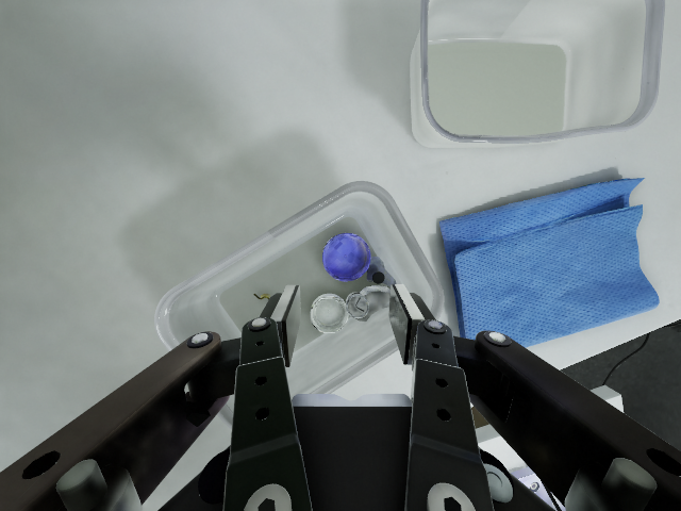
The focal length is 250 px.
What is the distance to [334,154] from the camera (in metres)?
0.208

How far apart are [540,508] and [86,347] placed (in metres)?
0.290

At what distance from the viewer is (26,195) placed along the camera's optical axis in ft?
0.613

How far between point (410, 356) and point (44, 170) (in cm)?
28.4

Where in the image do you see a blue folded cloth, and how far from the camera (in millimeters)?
(552, 241), 230 millimeters

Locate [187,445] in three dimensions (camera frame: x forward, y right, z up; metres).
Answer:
(0.072, -0.044, -0.055)

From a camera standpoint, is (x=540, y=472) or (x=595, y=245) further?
(x=595, y=245)

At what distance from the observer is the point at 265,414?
5.3 centimetres

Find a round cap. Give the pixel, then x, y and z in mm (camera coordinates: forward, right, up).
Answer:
(334,317), at (218, -5, -54)

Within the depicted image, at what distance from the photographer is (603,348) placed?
0.839ft

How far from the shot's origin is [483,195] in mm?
226

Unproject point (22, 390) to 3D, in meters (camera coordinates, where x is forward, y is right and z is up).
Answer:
(0.200, -0.255, -0.108)

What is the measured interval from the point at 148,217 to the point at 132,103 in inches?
3.37

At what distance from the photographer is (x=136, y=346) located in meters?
0.206

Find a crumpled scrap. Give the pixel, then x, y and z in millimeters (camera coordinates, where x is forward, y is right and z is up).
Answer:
(377,297), at (211, 31, -36)

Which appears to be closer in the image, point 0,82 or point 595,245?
point 0,82

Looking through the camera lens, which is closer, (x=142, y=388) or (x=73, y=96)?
(x=142, y=388)

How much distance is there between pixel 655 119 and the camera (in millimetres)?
237

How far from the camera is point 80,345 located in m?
0.201

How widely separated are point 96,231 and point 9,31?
14.7cm
